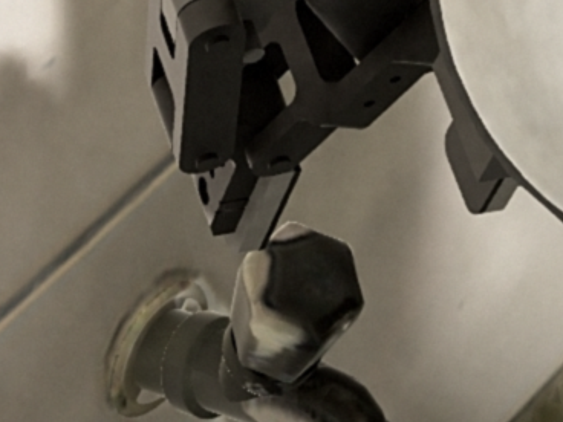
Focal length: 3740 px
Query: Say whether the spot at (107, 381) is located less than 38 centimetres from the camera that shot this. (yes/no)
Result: no
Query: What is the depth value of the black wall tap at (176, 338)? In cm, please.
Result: 91.9
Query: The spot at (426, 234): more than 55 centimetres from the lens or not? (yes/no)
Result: yes
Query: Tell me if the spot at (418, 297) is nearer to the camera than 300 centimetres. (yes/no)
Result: yes
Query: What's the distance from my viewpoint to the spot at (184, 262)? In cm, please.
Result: 92.9
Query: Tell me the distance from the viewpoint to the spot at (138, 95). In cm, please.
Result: 88.1
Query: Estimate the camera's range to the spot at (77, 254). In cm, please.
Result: 88.8
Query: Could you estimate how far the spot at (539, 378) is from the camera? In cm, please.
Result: 112.5
